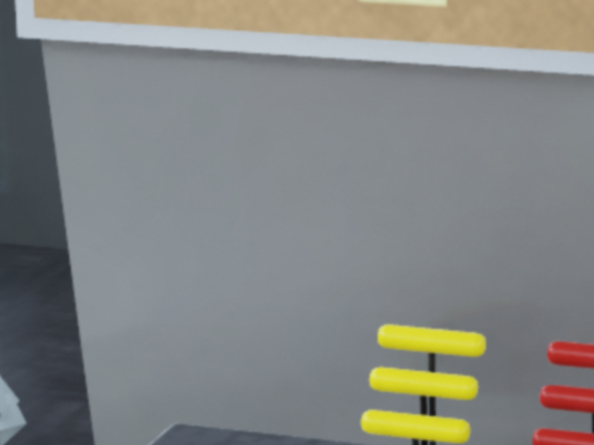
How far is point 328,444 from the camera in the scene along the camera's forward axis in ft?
8.08

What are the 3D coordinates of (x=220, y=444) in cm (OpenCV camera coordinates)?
(-6.8, 19.8, 247.1)

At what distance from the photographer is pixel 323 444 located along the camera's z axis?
8.085 ft

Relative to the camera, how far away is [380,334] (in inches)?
91.88

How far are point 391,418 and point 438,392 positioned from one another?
0.146ft

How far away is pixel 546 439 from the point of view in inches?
88.81

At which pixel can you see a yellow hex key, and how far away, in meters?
(393,341), 2.329 meters

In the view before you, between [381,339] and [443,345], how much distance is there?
5.4 cm

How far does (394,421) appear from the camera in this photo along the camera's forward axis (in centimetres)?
230.0

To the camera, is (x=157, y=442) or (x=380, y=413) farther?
(x=157, y=442)

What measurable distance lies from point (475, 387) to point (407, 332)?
3.00 inches

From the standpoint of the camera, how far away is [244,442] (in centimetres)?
247.3

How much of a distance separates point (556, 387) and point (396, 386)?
13.6cm

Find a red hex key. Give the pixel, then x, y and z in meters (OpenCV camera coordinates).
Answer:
(565, 400), at (0.220, 0.146, 2.264)

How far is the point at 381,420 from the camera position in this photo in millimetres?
2304

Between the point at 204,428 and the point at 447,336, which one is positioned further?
the point at 204,428

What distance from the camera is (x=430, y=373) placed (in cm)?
231.0

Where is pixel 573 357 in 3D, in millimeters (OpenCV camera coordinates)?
(227, 111, 2276)
